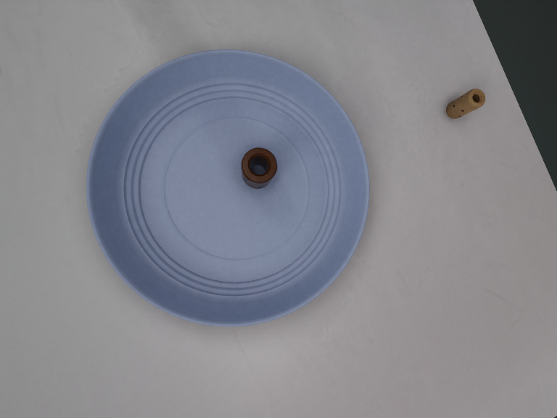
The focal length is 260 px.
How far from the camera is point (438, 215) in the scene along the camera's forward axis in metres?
0.237

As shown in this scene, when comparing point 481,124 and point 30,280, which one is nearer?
point 30,280

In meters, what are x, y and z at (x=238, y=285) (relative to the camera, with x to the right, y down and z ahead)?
(-0.031, 0.059, 0.204)

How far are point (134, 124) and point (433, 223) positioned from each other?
0.260 meters

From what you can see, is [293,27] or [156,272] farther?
[293,27]

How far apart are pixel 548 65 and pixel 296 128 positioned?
5.621 feet

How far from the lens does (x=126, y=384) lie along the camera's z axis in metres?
0.194

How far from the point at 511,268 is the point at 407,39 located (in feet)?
0.765

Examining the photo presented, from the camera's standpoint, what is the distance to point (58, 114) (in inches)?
7.87

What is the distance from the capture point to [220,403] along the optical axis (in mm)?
202

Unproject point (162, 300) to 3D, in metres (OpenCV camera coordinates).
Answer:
(-0.079, 0.062, 0.179)

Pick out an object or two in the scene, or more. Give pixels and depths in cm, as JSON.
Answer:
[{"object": "brown hollow cylinder", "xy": [259, 153], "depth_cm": 18.2}, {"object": "cork", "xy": [476, 96], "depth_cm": 22.4}, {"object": "light blue plate", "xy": [188, 112], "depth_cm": 20.9}]

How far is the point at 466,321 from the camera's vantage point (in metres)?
0.234

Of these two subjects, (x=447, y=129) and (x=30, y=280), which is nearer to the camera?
(x=30, y=280)

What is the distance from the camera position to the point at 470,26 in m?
0.255

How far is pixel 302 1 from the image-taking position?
0.233m

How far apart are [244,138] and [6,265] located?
196 mm

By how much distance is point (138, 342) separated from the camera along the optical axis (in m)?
0.197
